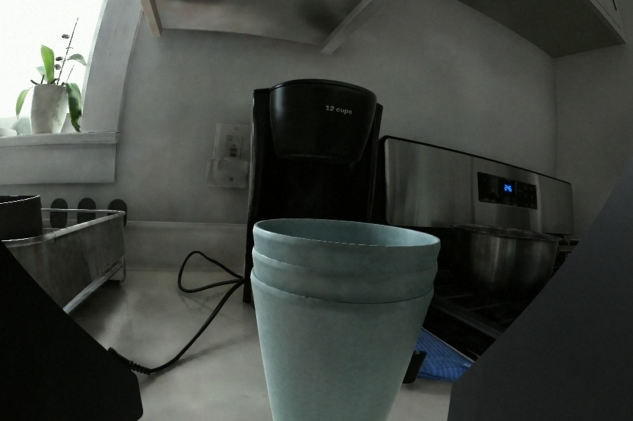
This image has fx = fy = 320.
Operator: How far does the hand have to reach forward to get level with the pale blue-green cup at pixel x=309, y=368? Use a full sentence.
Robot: In the pointing direction, the distance still to close between the jaws and the pale blue-green cup at pixel x=309, y=368 is 0.060 m.
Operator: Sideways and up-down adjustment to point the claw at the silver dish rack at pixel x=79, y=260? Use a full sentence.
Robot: To point right at the silver dish rack, I need to shift 0.240 m to the left and 0.021 m up.
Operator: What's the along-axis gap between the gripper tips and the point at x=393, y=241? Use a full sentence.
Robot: Ignoring sideways offset, the point at x=393, y=241 is ahead of the fingertips along the gripper's axis by 0.119 m.
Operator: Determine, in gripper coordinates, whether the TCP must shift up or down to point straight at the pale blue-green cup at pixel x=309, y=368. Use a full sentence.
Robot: To aim directly at the pale blue-green cup at pixel x=309, y=368, the end effector must shift, in its own frame, down.
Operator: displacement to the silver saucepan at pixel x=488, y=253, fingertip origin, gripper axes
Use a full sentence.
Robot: The three-part move needed to put the fingertips on the silver saucepan at pixel x=488, y=253 is 0.234 m to the right, 0.026 m up and 0.343 m forward.
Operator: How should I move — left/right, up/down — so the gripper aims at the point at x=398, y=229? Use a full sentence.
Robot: For a straight-on approach to the point at x=398, y=229, shift the end effector 0.051 m to the right and 0.047 m up.
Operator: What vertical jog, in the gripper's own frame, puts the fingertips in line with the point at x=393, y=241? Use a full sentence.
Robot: The up/down offset of the point at x=393, y=241 from the tool axis, in gripper coordinates, is 0.040 m up.
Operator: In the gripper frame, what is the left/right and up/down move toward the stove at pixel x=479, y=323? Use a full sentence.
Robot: The in-plane displacement from the gripper axis to the stove at pixel x=479, y=323 amounts to 0.189 m to the right and 0.055 m down.
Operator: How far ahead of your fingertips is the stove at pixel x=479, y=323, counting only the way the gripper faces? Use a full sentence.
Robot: The forward offset of the stove at pixel x=479, y=323 from the gripper's fingertips along the approach axis is 0.277 m.
